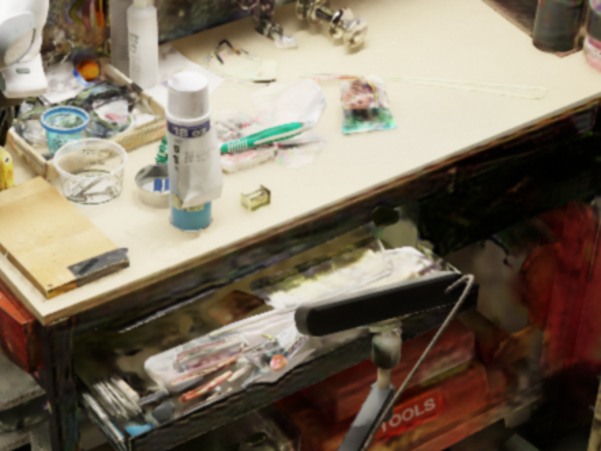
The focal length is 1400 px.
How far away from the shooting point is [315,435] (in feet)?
8.654

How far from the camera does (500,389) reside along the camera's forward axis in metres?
2.942

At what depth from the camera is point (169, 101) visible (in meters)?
2.050

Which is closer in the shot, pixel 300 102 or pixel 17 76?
pixel 17 76

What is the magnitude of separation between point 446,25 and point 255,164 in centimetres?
62.3

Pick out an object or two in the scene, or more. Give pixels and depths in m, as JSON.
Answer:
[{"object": "wooden board", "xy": [17, 226], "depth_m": 2.128}, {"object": "clear tub", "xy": [109, 153], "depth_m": 2.255}, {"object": "black cylinder", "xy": [563, 26], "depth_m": 2.621}, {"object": "blue cup", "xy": [67, 126], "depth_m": 2.335}, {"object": "tall spray can", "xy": [190, 211], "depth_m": 2.147}]

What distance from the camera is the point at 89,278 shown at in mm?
2047

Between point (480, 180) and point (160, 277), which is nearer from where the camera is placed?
point (160, 277)

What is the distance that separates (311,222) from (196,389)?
334mm

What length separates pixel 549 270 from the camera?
292.0 cm

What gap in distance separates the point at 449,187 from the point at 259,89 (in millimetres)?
387

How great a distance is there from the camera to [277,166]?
2.324m

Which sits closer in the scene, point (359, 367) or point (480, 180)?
point (480, 180)

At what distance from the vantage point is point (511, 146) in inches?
97.75

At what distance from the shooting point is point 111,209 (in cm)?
221.2

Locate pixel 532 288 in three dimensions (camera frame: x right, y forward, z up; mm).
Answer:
(480, 2919, -130)

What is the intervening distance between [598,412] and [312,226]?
2.595 ft

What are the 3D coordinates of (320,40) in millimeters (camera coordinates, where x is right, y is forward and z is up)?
(39, 2676, 354)
